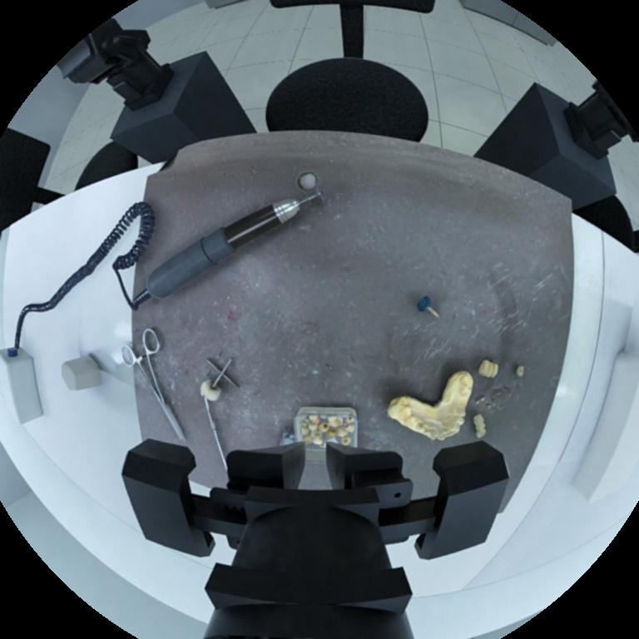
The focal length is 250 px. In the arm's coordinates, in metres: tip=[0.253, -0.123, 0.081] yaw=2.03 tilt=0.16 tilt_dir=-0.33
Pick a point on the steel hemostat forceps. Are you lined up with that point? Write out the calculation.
Steel hemostat forceps: at (167, 409)
Where the gripper would land: (319, 432)
Error right in the picture: about -0.162 m
Error up in the picture: about -0.003 m
Picture right, in the arm's axes = (cos(yaw), sin(yaw)) = (cos(2.03), sin(2.03)) = (-0.443, 0.896)
Picture up, in the arm's axes = (-sin(yaw), cos(yaw)) = (-0.896, -0.443)
Move = error right * picture right + error up * picture up = -0.162 * (-0.443, 0.896) + (-0.003) * (-0.896, -0.443) = (0.074, -0.144) m
Goal = tip + move = (0.253, -0.123) + (0.074, -0.144) = (0.327, -0.267) m
Length of the move = sqrt(0.074^2 + (-0.144)^2) = 0.162 m
Lined up (within 0.02 m)? 0.162 >= 0.02, so no
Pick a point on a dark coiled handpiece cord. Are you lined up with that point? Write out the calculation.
Dark coiled handpiece cord: at (134, 214)
Where the gripper would land: (319, 432)
Error right in the picture: about -0.200 m
Error up in the picture: about 0.206 m
Picture right, in the arm's axes = (cos(yaw), sin(yaw)) = (cos(2.03), sin(2.03)) = (-0.443, 0.896)
Picture up, in the arm's axes = (-sin(yaw), cos(yaw)) = (-0.896, -0.443)
Move = error right * picture right + error up * picture up = -0.200 * (-0.443, 0.896) + 0.206 * (-0.896, -0.443) = (-0.096, -0.270) m
Goal = tip + move = (0.253, -0.123) + (-0.096, -0.270) = (0.157, -0.393) m
Length of the move = sqrt((-0.096)^2 + (-0.270)^2) = 0.287 m
Lined up (within 0.02 m)? 0.287 >= 0.02, so no
